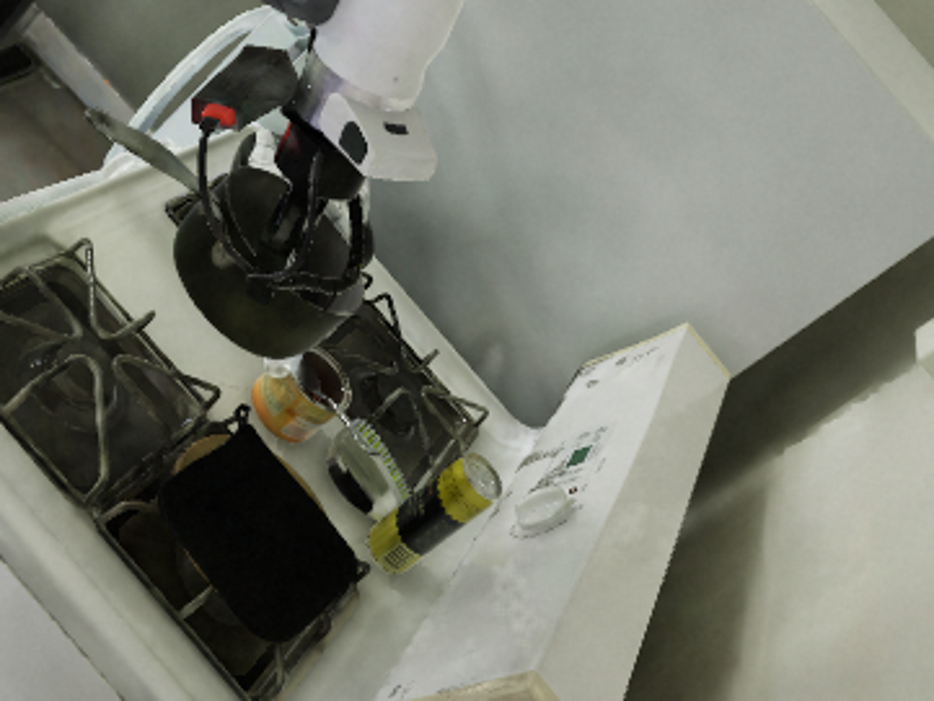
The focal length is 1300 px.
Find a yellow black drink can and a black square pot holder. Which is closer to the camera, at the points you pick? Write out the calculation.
Yellow black drink can: at (412, 518), depth ~ 129.1 cm
Black square pot holder: at (272, 518), depth ~ 115.8 cm
Comparison: 115.8 < 129.1
Answer: black square pot holder
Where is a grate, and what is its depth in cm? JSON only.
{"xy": [89, 252], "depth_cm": 124.2}
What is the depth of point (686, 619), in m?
1.412
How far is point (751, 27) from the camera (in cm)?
149.7
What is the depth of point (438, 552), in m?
1.401
